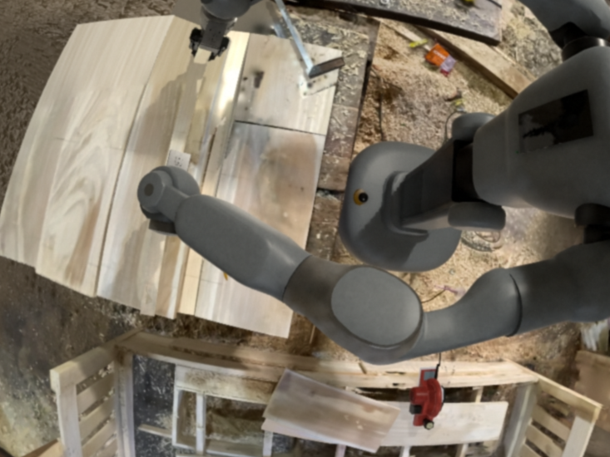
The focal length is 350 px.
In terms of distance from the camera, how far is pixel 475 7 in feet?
3.24

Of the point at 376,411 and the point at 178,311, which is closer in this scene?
the point at 178,311

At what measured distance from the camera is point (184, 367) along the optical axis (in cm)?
130.4

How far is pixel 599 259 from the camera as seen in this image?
13.07 inches

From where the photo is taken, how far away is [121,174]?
32.57 inches

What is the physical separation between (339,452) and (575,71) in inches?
61.74

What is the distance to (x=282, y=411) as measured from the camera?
124.7 cm

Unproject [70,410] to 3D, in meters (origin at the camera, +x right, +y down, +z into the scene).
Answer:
(-0.813, 0.647, 0.920)

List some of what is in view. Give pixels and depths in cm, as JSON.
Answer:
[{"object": "slatted wooden panel", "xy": [96, 361], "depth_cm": 112.8}, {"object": "long narrow pale wooden strip", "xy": [180, 142], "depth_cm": 77.9}, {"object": "pale board", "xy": [282, 104], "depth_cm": 86.8}]

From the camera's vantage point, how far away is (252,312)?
0.84 m

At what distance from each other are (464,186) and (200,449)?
1.48 m

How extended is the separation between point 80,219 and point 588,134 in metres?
1.10

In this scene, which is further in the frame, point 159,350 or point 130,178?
point 159,350

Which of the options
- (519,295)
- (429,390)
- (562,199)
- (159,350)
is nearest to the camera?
(519,295)

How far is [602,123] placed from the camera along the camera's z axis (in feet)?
1.09

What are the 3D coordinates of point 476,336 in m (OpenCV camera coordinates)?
(0.200, 0.127, 0.363)

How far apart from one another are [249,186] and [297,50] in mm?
405

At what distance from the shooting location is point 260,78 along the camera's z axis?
87.0 cm
